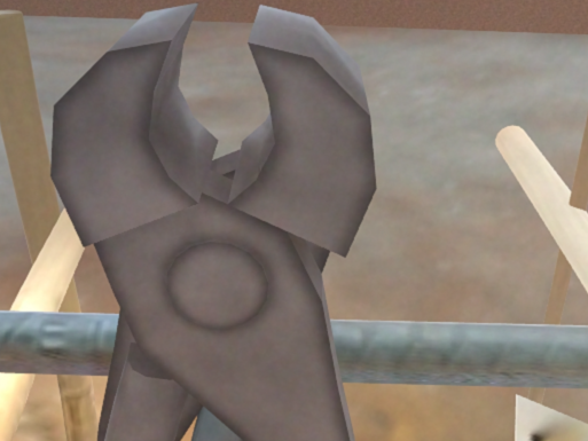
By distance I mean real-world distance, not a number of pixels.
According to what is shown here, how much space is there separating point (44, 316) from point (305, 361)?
0.256 ft

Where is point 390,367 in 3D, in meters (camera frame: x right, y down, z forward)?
(0.018, 0.028, 0.139)

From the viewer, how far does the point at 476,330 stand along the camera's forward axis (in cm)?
14.2

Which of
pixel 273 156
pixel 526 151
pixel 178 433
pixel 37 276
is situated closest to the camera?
pixel 273 156

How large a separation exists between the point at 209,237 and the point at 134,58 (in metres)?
0.020

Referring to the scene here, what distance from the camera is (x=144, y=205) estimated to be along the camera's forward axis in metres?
0.071

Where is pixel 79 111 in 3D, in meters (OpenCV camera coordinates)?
(-0.020, -0.010, 0.067)

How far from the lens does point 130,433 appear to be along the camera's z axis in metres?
0.089

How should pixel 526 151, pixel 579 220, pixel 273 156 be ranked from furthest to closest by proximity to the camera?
pixel 526 151 → pixel 579 220 → pixel 273 156

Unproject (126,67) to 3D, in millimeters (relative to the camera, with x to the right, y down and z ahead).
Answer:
(-15, -14, 65)

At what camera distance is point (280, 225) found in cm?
7.2

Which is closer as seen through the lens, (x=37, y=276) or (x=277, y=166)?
(x=277, y=166)

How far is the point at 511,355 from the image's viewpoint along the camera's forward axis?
13.9cm

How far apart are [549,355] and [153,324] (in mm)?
87

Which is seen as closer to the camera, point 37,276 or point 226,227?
point 226,227

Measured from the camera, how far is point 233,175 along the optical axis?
0.079 m

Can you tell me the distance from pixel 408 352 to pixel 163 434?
0.204ft

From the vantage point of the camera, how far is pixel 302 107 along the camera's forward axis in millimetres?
66

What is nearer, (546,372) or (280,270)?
(280,270)

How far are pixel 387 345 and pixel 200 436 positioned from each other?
0.188 feet

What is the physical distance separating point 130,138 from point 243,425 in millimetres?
39

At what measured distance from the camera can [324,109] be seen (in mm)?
66

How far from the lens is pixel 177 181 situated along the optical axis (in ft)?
0.231
